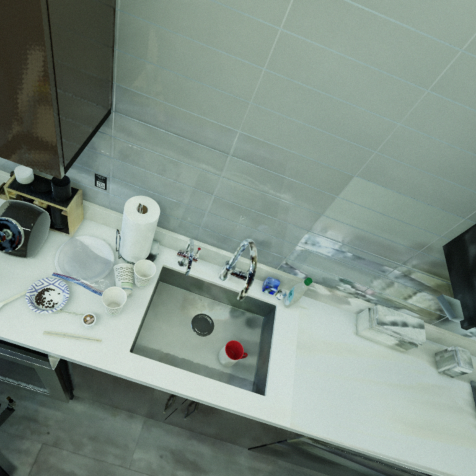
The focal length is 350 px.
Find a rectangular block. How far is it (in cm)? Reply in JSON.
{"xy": [380, 313], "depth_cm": 156.5}
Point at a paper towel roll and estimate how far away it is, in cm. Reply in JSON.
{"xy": [141, 244], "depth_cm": 138.6}
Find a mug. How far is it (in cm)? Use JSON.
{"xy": [229, 353], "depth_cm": 159.1}
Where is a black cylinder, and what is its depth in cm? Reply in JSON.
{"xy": [63, 192], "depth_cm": 134.7}
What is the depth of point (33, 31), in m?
0.64
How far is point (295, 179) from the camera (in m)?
1.18
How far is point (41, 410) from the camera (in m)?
1.86
